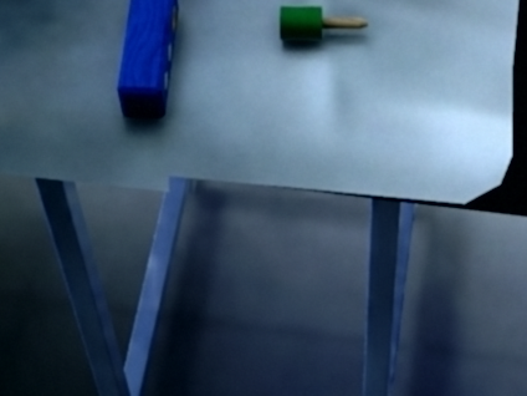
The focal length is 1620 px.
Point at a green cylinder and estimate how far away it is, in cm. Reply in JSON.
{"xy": [305, 29], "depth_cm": 88.1}
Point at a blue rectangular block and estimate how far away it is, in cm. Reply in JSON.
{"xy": [159, 9], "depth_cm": 87.0}
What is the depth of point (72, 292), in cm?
124.1
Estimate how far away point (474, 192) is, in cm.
84.3
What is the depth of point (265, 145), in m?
0.85
